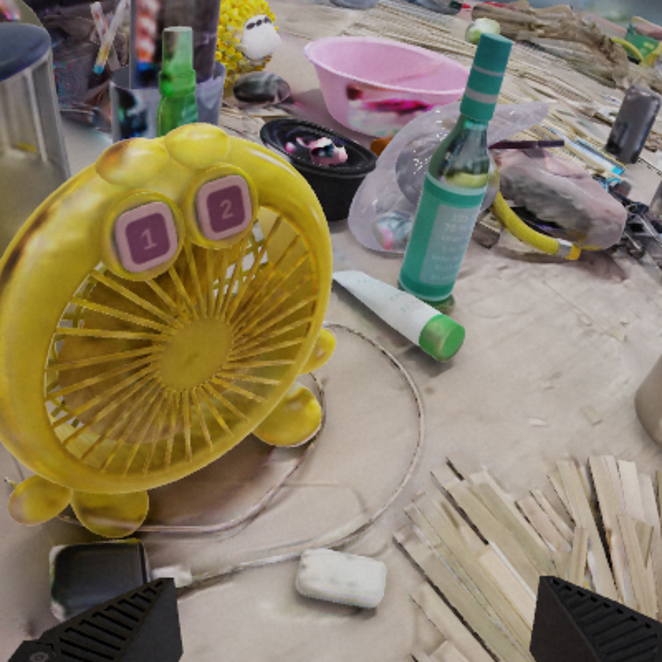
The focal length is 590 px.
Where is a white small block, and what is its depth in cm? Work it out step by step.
Pixel: (340, 575)
Opposite edges: (299, 569), (383, 586)
Size in the image = √((383 − 299)² + (586 − 569)²) = 86 px
Real size ≈ 4.8 cm
Distance from the camera = focal length × real size / size in the image = 590 × 4.8 / 86 = 32.9 cm
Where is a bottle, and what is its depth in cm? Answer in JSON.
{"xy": [163, 0], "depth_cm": 38.8}
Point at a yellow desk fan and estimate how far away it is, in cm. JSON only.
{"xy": [153, 201], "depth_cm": 21.4}
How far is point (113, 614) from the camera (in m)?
0.14
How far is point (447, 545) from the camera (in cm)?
35.5
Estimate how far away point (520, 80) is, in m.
1.09
